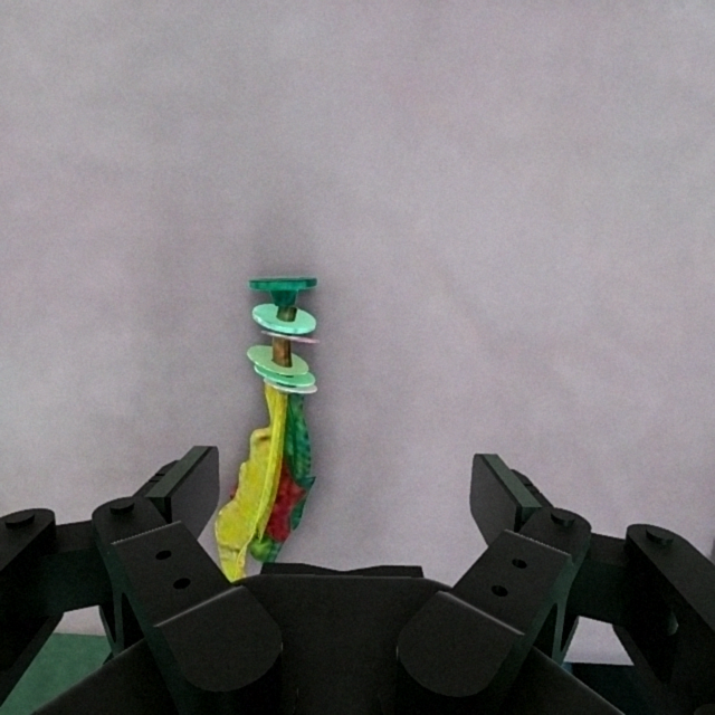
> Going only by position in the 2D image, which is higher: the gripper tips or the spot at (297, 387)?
The spot at (297, 387) is higher in the 2D image.
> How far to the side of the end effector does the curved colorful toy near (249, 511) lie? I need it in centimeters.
Close to 5.9 centimeters to the left.
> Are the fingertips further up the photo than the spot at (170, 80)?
No.
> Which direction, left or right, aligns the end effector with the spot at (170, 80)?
For the spot at (170, 80), it's left.
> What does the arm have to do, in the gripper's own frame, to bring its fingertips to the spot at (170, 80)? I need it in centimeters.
In the end effector's own frame, reaching the spot at (170, 80) takes a move of 9.9 centimeters to the left, 17.5 centimeters up and 11.9 centimeters forward.
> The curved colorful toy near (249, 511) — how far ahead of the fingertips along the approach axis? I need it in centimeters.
The curved colorful toy near (249, 511) is 9.4 centimeters ahead.
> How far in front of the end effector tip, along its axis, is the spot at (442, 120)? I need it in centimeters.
About 11.9 centimeters along the axis.
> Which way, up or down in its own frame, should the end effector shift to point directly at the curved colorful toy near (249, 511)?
To aim directly at the curved colorful toy near (249, 511), the end effector must shift, in its own frame, down.
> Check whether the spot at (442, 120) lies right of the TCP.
Yes
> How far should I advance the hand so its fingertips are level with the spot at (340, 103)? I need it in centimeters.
11.9 centimeters forward.
